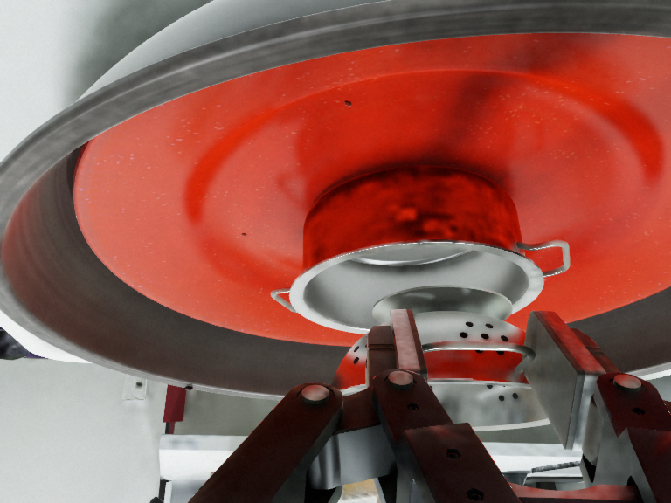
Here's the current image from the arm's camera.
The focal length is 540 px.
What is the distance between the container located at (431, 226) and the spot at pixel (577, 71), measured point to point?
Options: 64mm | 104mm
64mm
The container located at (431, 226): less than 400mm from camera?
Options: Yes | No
Yes
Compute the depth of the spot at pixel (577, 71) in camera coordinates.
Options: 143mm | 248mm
143mm
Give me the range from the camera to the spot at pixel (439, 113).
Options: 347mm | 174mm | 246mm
174mm
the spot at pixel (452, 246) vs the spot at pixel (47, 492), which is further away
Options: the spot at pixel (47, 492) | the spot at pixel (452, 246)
the spot at pixel (47, 492)
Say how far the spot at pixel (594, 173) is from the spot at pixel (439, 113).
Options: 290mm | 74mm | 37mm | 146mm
74mm
